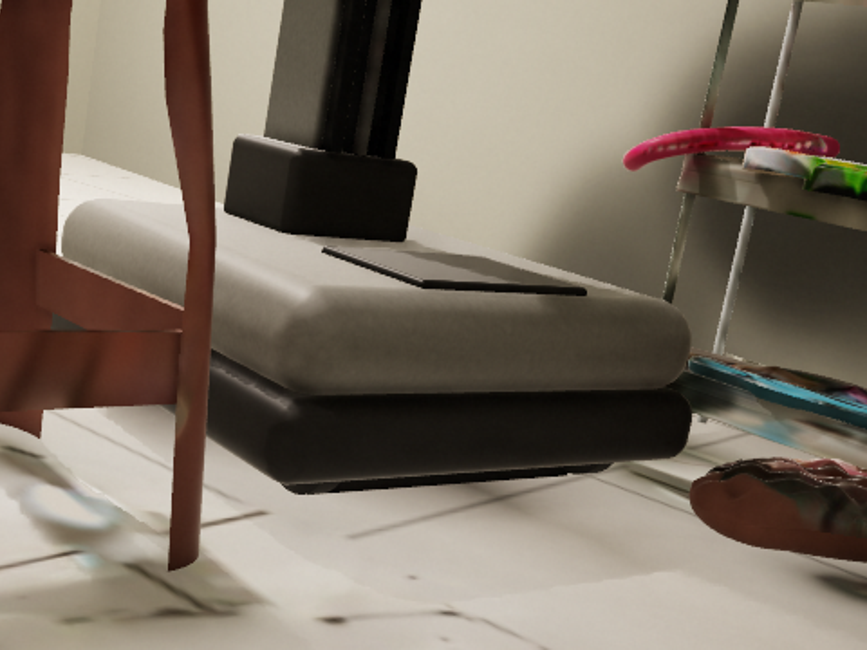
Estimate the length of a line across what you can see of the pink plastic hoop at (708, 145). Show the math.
Real size ~ 22.8 cm
Endpoints: (626, 152), (832, 137)
Apparent size = sqrt((832 - 626)**2 + (152 - 137)**2) = 207 px
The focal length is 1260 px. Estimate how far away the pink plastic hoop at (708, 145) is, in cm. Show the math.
Depth = focal length * real size / apparent size = 1260 * 22.8 / 207 = 138.8 cm
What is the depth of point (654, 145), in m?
1.387
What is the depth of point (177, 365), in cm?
84.2
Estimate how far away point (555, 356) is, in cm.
109.6
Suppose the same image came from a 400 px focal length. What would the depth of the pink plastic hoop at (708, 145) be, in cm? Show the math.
Depth = focal length * real size / apparent size = 400 * 22.8 / 207 = 44.1 cm
